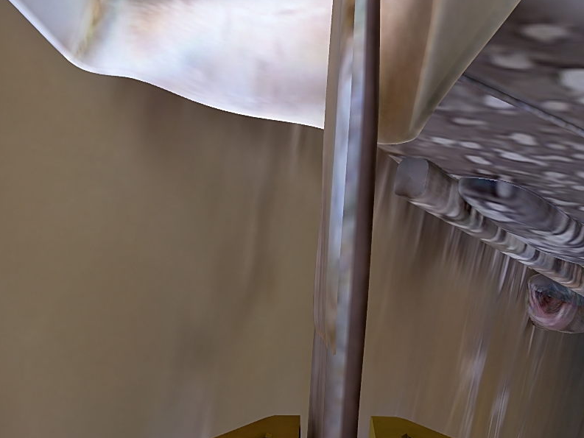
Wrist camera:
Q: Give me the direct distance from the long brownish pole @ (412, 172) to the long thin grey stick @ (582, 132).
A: 16.8 cm.
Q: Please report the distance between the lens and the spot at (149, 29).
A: 20.9 cm.
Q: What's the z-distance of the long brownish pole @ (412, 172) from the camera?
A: 49.7 cm.
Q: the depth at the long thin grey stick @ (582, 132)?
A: 34.3 cm.
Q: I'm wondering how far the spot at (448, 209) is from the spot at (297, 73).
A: 34.5 cm.
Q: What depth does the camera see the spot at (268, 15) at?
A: 20.7 cm.
